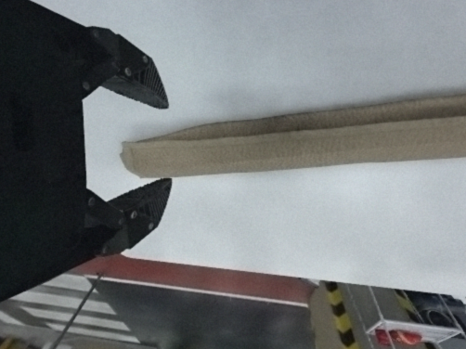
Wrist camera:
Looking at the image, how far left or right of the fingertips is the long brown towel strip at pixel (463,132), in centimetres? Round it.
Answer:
right 34 cm
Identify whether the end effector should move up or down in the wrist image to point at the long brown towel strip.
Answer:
up
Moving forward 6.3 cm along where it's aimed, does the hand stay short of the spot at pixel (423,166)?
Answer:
yes
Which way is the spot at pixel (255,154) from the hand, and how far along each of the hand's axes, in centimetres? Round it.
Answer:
right 9 cm, down 2 cm, forward 8 cm
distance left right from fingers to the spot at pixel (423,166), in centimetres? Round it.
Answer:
right 35 cm
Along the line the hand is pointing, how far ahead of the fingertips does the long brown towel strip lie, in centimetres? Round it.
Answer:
approx. 7 cm
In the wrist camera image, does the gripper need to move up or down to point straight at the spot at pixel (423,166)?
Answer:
down
